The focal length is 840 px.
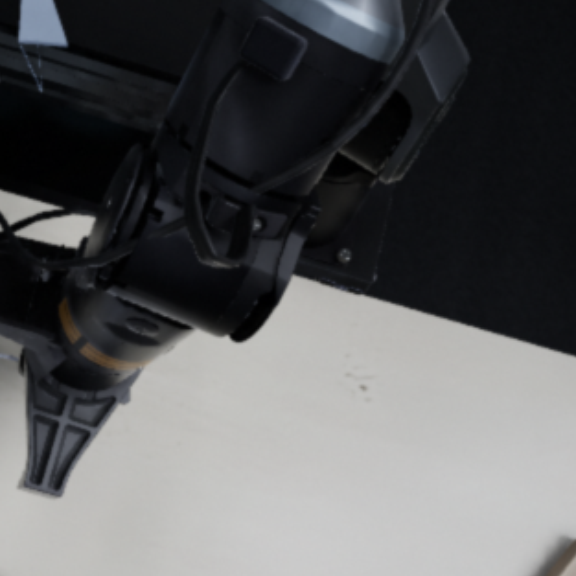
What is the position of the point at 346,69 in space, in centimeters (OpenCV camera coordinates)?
(1.6, -6.5, 25.8)

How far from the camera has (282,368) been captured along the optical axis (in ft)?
1.860

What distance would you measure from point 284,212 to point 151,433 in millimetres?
289

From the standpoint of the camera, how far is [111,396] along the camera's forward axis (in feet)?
1.381

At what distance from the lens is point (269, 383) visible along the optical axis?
1.840 feet

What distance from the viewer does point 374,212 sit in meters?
0.606

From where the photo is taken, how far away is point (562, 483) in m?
0.580

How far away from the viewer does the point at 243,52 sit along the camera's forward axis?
25.0cm

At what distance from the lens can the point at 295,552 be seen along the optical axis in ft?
1.712

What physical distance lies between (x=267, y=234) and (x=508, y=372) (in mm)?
365

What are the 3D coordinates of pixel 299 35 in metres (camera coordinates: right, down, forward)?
(0.002, -0.072, 0.249)

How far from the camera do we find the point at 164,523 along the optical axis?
20.06 inches

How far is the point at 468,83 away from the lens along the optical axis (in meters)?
1.679

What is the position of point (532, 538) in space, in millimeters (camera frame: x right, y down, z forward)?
(152, 160, 561)
